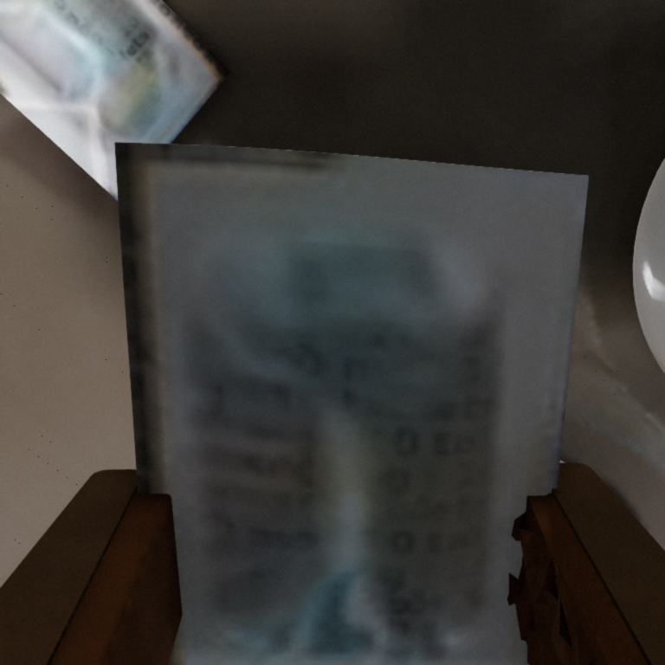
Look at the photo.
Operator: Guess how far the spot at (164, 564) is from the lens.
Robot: Around 6.0 centimetres.
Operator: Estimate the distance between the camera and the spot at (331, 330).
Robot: Around 5.6 centimetres.
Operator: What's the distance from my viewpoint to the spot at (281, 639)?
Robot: Around 6.6 centimetres.
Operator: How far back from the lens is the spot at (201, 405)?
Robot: Around 6.0 centimetres.
